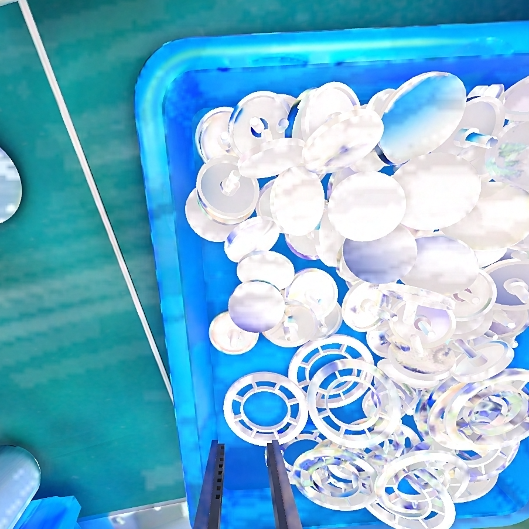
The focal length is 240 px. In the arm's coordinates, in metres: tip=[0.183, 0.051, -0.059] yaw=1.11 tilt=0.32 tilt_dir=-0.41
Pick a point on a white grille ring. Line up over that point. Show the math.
White grille ring: pixel (301, 422)
Spot straight below the gripper: (243, 400)
Error right in the image ≈ 0.040 m
Error up in the image ≈ -0.014 m
Image right, in the arm's axes = (cos(yaw), sin(yaw)) = (cos(1.11), sin(1.11)) = (0.445, 0.896)
Image up, in the arm's axes = (-sin(yaw), cos(yaw)) = (-0.896, 0.445)
Move = error right * image right + error up * image up = 0.040 * (0.445, 0.896) + (-0.014) * (-0.896, 0.445) = (0.030, 0.030) m
New position = tip + move = (0.183, 0.051) + (0.030, 0.030) = (0.213, 0.081) m
Length of the move = sqrt(0.030^2 + 0.030^2) = 0.042 m
Lined up to begin with (within 0.02 m)? 0.042 >= 0.02, so no
